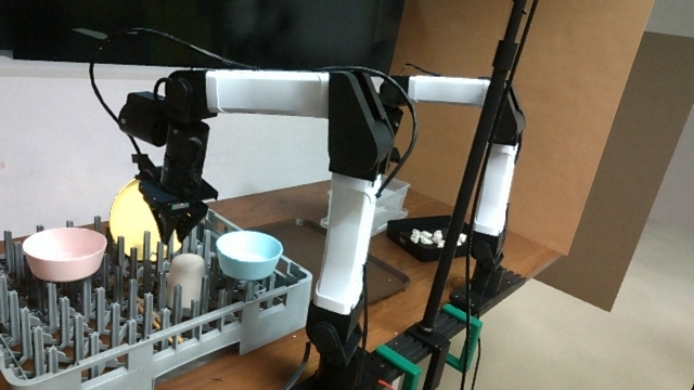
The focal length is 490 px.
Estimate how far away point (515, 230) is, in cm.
160.3
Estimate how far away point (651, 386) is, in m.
2.230
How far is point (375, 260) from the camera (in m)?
1.224
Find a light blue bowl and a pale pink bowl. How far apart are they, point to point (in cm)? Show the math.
Light blue bowl: pixel (254, 255), depth: about 96.1 cm
Pale pink bowl: pixel (55, 261), depth: about 75.2 cm
Offset across the image: about 26.3 cm
Depth offset = 96.1 - 75.2 = 20.9 cm
Straight-line distance = sqrt(offset across the image^2 + depth offset^2) = sqrt(26.3^2 + 20.9^2) = 33.6 cm
